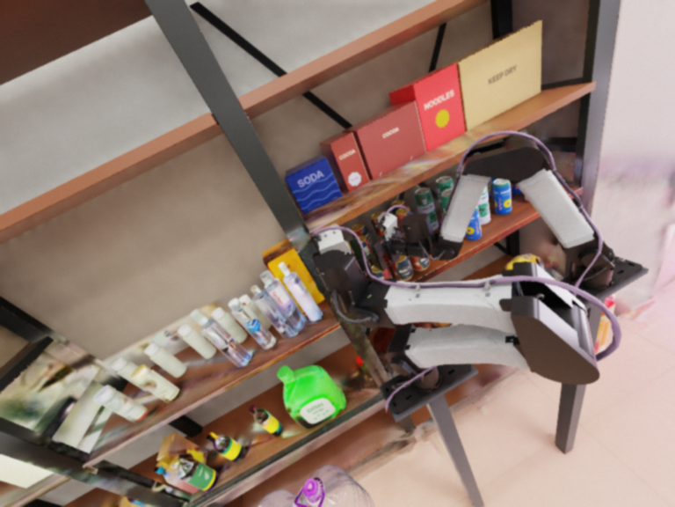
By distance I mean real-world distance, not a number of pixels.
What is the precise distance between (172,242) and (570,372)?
1.09 meters

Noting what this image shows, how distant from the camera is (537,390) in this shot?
1281 mm

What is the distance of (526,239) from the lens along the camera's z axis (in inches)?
52.04

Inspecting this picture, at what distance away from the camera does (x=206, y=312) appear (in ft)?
3.45

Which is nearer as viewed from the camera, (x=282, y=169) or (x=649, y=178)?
(x=282, y=169)

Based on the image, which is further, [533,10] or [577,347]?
[533,10]

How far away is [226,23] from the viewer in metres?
0.70

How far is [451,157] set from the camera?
0.69 m

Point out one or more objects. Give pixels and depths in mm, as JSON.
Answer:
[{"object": "clear bottle", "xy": [254, 329], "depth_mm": 817}, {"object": "tan carton", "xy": [509, 64], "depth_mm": 760}, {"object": "green plastic jug", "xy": [305, 386], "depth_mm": 981}, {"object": "red carton", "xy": [440, 120], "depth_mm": 773}, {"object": "maroon carton", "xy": [375, 139], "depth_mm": 744}]

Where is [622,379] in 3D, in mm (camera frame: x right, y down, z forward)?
(1389, 614, 1182)

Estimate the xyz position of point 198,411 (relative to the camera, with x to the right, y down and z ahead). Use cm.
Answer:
(-72.8, 82.5, 126.9)

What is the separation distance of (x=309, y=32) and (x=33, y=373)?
1.49 m

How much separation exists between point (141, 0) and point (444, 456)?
200.2 cm

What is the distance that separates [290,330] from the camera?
2.853 ft

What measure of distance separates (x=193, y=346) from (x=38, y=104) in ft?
2.77

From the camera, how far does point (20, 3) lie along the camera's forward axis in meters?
0.44

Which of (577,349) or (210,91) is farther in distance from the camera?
(210,91)

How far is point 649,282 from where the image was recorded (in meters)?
1.34
